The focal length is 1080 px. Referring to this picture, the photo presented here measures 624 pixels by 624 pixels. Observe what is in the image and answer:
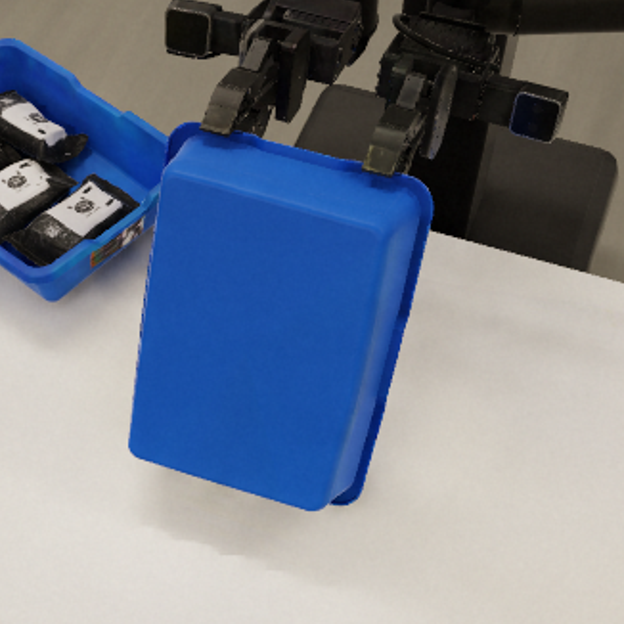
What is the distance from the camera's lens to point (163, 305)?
0.921 meters

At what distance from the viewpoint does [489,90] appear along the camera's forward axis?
1.037m

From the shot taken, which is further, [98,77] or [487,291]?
[98,77]

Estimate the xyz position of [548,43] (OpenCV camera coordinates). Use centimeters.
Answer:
(54.5, -61.3, 263.5)

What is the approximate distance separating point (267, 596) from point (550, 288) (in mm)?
474

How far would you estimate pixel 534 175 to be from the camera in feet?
6.476

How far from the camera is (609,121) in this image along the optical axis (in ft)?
8.127

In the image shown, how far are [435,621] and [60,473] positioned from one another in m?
0.389

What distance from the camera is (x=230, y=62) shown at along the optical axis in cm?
257.8

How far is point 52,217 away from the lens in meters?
1.194

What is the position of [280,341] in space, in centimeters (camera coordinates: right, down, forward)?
(-2.6, 2.6, 90.3)

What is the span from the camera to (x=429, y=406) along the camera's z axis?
110.1cm

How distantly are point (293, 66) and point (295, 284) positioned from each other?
234mm

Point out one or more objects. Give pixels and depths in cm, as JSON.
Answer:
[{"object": "black packet", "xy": [56, 148], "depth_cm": 127.1}, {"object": "empty blue bin", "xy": [334, 253], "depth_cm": 86.7}]

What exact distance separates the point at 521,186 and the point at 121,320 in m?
1.006

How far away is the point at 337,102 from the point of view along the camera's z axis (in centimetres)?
207.8
